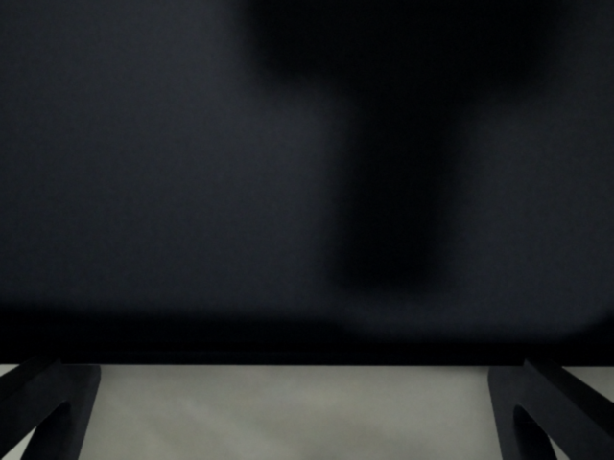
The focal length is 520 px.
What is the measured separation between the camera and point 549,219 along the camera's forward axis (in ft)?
0.279

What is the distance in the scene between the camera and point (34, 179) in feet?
0.272

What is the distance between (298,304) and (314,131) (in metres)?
0.031

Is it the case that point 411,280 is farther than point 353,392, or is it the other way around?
point 353,392

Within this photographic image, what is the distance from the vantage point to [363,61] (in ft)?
0.246

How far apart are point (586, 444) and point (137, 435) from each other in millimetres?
100

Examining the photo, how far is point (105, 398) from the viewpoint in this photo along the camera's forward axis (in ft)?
0.407

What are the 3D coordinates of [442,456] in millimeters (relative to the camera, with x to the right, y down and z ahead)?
(34, 57, 131)

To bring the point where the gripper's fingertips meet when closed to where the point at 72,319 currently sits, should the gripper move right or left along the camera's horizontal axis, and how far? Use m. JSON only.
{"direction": "left", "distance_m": 0.040}

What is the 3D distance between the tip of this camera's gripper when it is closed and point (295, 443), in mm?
29

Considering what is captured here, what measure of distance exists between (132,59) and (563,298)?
81mm

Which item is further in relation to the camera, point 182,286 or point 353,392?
point 353,392

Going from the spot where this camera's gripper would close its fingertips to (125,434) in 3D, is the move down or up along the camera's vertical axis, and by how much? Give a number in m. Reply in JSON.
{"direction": "down", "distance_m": 0.023}

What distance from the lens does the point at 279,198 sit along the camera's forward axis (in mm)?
84

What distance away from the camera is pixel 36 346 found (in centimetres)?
9.9

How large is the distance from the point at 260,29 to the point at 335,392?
84 millimetres

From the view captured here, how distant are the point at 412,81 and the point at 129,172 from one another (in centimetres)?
4.6

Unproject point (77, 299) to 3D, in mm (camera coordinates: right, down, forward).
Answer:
(-41, 12, 92)

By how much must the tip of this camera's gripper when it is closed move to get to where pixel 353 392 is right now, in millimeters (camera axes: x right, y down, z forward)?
(14, 11, 6)

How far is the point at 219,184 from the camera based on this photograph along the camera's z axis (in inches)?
3.27

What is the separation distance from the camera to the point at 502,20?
0.073m

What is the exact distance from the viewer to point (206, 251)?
8.8 cm

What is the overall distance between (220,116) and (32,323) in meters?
0.053

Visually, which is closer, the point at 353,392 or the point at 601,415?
the point at 601,415

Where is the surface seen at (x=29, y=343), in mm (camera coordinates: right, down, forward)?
(-54, 22, 100)
